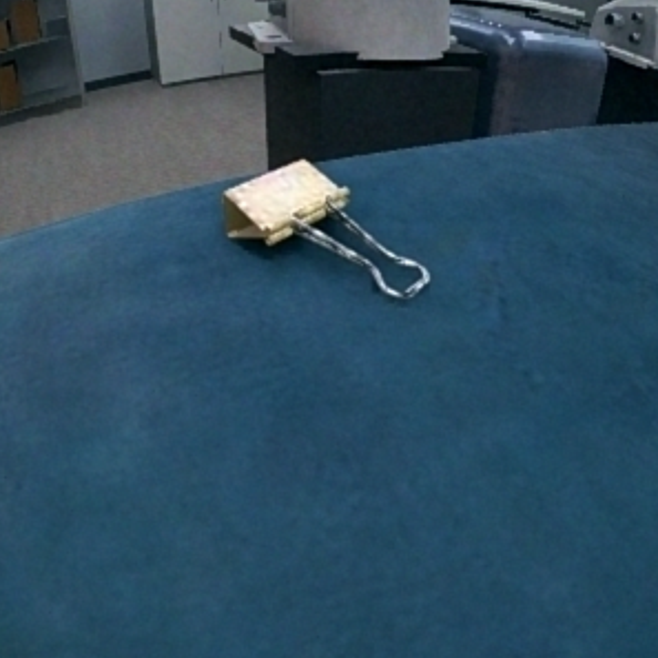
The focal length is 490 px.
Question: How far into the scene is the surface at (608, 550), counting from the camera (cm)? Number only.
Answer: 7.1

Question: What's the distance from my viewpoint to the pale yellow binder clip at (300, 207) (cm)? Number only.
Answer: 13.3

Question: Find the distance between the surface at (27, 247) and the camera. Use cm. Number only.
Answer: 13.3

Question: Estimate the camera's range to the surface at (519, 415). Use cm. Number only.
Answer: 9.4

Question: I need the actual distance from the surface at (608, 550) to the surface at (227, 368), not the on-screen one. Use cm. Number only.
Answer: 8.2

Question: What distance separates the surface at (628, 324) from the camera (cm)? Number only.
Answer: 11.6

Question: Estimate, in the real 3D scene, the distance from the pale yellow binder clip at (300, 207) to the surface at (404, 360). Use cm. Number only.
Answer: 5.5

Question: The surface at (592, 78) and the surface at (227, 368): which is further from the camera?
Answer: surface at (592, 78)

